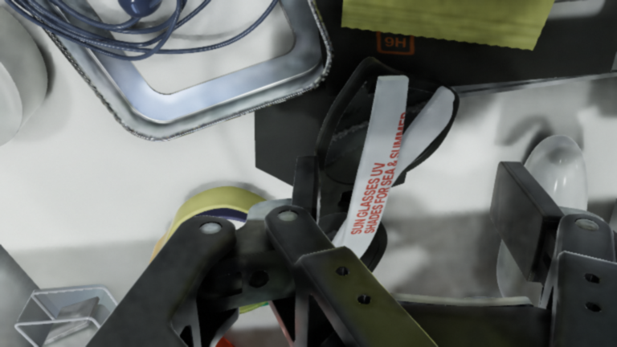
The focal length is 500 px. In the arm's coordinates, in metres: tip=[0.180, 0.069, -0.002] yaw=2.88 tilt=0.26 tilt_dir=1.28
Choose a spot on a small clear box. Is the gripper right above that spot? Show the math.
Small clear box: pixel (89, 301)
Spot straight below the gripper: (397, 144)
Error right in the image ~ -0.145 m
Error up in the image ~ -0.105 m
Image right, in the arm's axes = (cos(yaw), sin(yaw)) = (cos(2.88), sin(2.88)) = (-0.966, 0.259)
Image up, in the arm's axes = (-sin(yaw), cos(yaw)) = (-0.259, -0.966)
Move = error right * image right + error up * image up = -0.145 * (-0.966, 0.259) + (-0.105) * (-0.259, -0.966) = (0.167, 0.064) m
New position = tip + move = (0.180, 0.069) + (0.167, 0.064) = (0.347, 0.133) m
Distance to move = sqrt(0.167**2 + 0.064**2) = 0.179 m
Lined up (within 0.02 m)? 0.179 >= 0.02, so no
